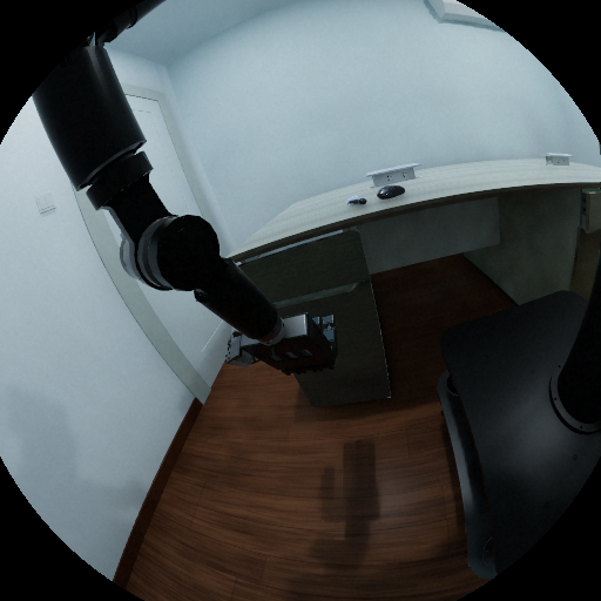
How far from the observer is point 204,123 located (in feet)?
4.776

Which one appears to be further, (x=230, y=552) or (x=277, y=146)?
(x=277, y=146)

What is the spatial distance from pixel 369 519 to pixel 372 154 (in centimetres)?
205.9

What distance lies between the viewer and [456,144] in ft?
4.158

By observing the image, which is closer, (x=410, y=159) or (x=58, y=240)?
(x=58, y=240)

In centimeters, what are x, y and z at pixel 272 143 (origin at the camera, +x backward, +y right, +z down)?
(-152.1, -21.4, -121.7)

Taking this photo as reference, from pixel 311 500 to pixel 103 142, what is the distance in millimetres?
940

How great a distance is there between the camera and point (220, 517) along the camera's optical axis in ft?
1.880

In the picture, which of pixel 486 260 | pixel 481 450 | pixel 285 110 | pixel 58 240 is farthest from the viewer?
pixel 285 110

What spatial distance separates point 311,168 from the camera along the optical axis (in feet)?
5.226

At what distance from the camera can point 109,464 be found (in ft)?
1.762

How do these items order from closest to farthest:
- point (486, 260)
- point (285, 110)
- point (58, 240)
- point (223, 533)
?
point (223, 533) → point (58, 240) → point (486, 260) → point (285, 110)

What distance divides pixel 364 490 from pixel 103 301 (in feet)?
4.052

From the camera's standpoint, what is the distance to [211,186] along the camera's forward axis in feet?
5.741

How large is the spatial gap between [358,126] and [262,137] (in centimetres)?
74.5

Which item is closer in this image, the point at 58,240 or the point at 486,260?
the point at 58,240

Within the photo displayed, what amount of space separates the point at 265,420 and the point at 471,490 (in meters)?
0.872

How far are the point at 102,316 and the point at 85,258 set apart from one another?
262mm

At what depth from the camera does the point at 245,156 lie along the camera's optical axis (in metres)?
1.595

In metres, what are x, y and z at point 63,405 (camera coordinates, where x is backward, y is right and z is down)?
(-0.461, -0.848, 0.376)

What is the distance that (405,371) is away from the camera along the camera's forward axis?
0.932 metres

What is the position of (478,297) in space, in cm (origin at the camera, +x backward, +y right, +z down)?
(-110.8, 105.8, -1.7)

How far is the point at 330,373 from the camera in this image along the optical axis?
79.1 cm
